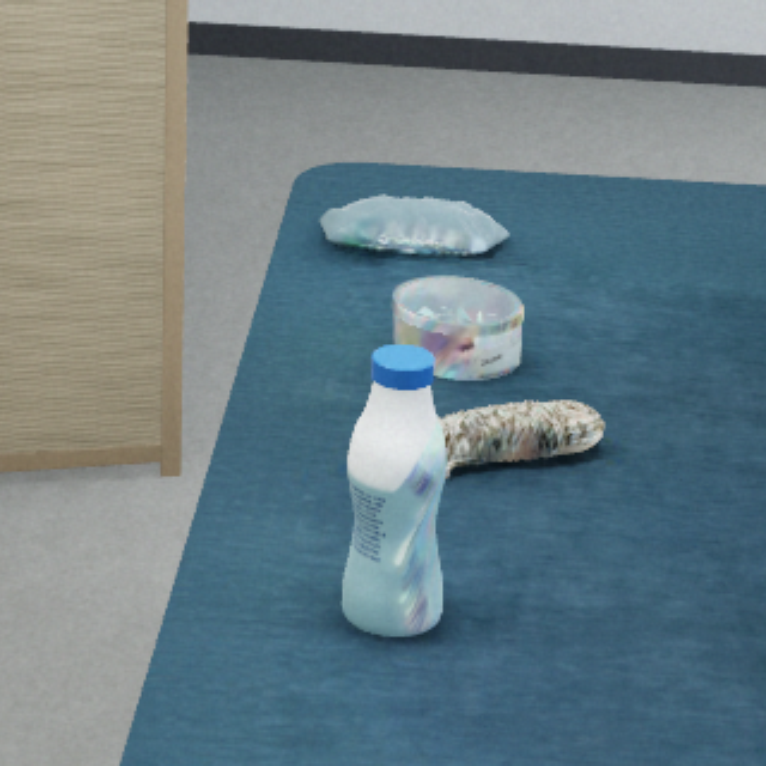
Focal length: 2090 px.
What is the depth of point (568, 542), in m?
1.47
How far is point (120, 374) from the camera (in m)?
3.04
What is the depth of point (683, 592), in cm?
141.6
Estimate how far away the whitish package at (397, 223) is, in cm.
197.9
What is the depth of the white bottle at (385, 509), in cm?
129.4
